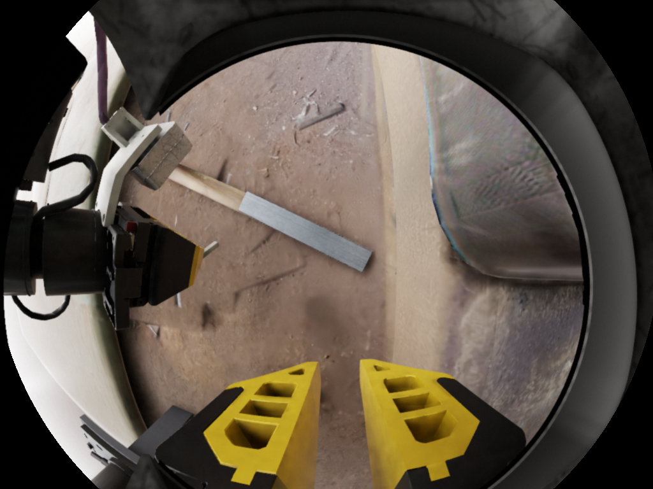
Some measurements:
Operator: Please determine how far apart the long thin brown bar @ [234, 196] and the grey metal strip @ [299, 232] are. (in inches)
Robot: 3.5 in
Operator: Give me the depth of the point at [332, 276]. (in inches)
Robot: 9.6 in
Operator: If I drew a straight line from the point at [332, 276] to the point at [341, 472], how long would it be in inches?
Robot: 13.5 in
